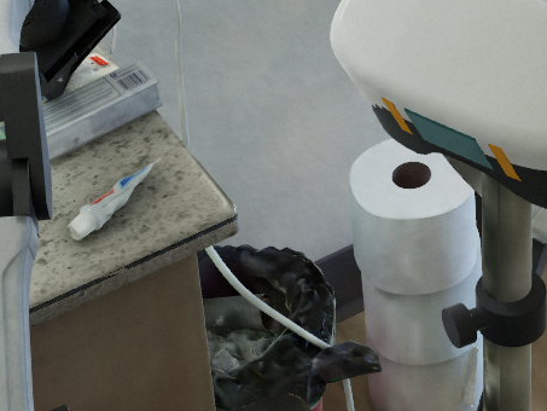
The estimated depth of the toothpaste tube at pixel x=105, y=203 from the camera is 279 centimetres.
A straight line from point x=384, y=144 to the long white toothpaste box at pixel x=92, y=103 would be 77 centimetres long.
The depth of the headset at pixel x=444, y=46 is 189 centimetres.
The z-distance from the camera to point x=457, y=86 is 188 centimetres.
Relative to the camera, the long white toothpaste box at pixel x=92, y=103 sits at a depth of 287 centimetres.
